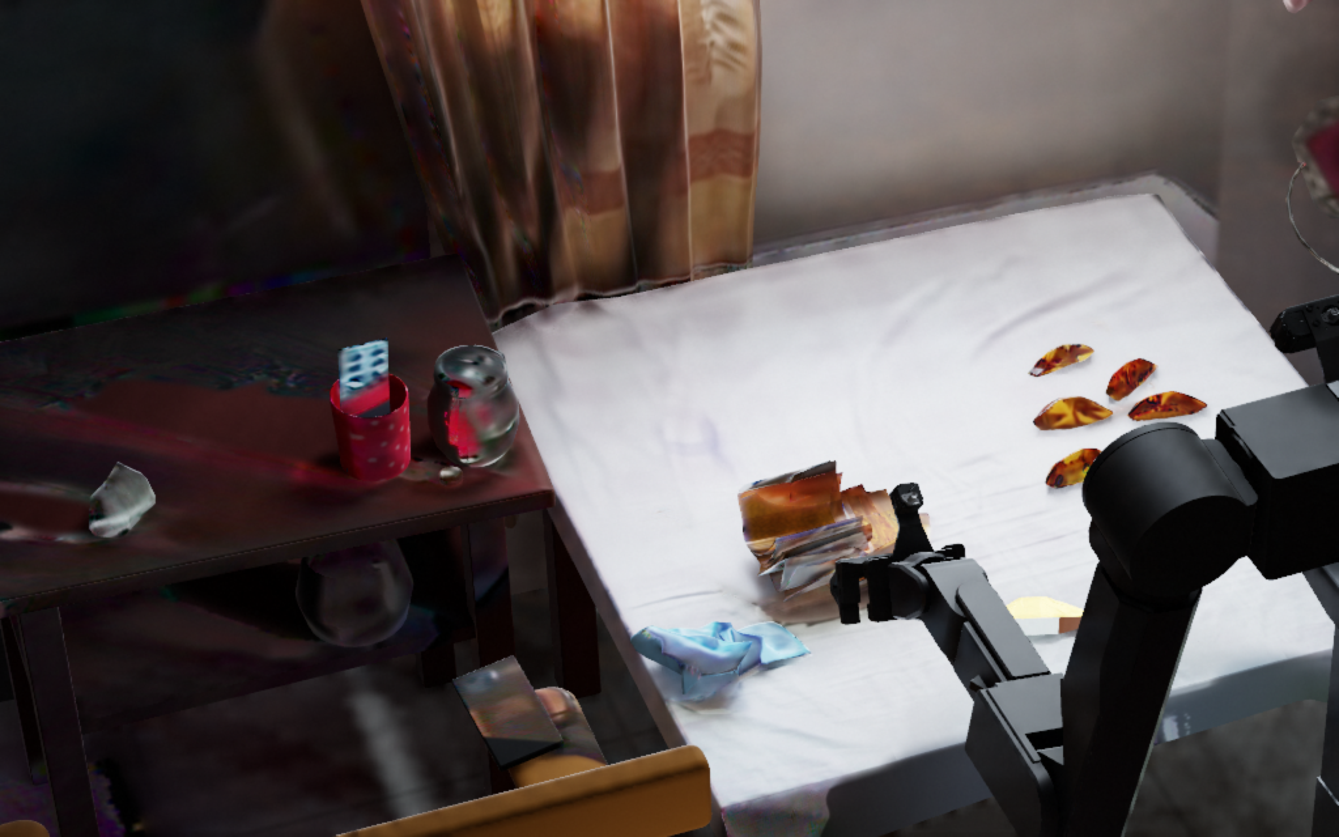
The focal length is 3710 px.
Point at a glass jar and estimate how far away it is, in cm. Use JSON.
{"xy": [470, 375], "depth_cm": 416.2}
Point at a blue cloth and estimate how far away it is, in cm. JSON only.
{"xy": [706, 657], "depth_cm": 401.5}
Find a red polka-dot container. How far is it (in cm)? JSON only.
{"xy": [366, 451], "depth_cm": 417.8}
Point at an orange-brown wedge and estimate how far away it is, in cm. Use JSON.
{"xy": [1159, 404], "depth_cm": 438.8}
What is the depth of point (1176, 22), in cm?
474.4
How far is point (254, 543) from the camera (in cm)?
412.9
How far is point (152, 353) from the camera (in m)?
4.418
